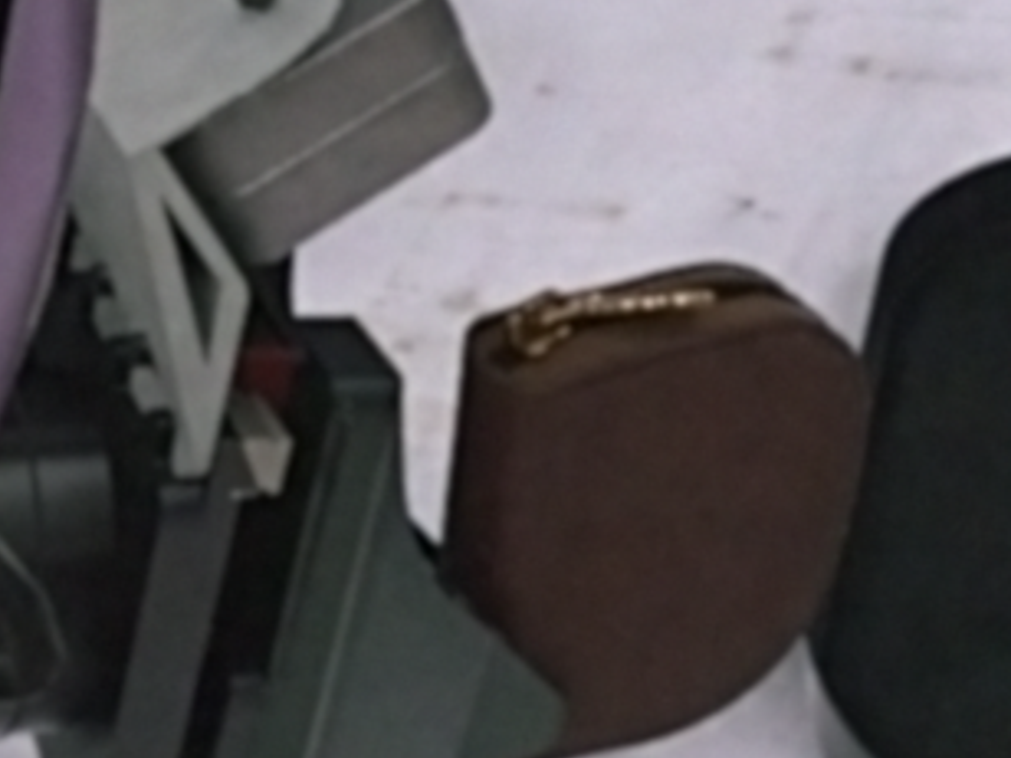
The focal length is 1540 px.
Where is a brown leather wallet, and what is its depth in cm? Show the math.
Position in the image: (625, 569)
Edges: (439, 550), (859, 470)
Size in the image = √((859 − 439)² + (550 − 470)²) = 428 px
Actual size ≈ 9.0 cm
Depth = focal length × actual size ÷ size in the image = 1540 × 9.0 ÷ 428 = 32.4 cm
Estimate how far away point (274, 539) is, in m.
0.230
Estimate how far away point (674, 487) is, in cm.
29.2
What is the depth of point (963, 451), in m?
0.459
